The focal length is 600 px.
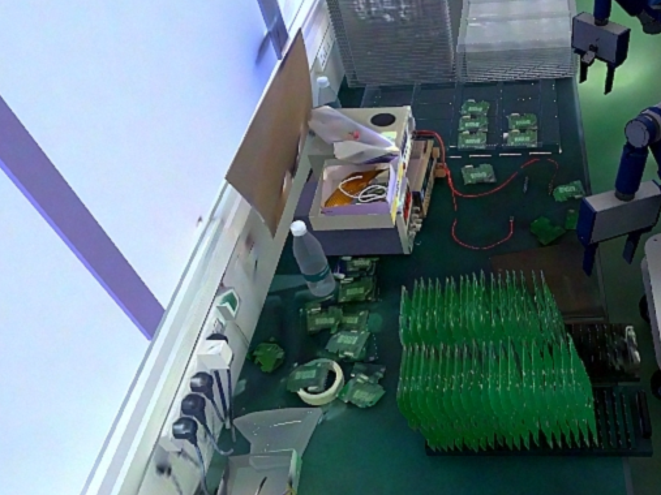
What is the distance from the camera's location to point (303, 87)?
157.9 centimetres

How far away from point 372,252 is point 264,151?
344 mm

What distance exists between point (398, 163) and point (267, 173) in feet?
1.024

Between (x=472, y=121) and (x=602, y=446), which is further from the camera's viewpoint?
(x=472, y=121)

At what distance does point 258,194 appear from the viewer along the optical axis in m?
1.290

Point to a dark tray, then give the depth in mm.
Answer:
[429,110], 1870 mm

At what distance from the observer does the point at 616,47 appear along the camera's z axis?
4.723 ft

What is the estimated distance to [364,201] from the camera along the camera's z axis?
1.357 metres

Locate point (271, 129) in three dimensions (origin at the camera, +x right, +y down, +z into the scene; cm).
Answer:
(-12.0, -25.5, 138.9)

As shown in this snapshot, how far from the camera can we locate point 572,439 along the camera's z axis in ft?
3.294

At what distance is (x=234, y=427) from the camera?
122.4cm

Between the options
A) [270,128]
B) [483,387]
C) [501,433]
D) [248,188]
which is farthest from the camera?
[270,128]

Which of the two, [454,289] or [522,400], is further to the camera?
[454,289]

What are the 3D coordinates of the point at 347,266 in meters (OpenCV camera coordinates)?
(0.044, 0.047, 1.477)

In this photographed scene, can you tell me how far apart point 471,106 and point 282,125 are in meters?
0.671

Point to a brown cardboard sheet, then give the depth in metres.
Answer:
(260, 162), 1.316 metres

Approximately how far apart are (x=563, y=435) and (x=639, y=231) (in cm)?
41.9

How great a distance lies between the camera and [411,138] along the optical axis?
155.7 cm

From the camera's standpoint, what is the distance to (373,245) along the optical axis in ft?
4.774
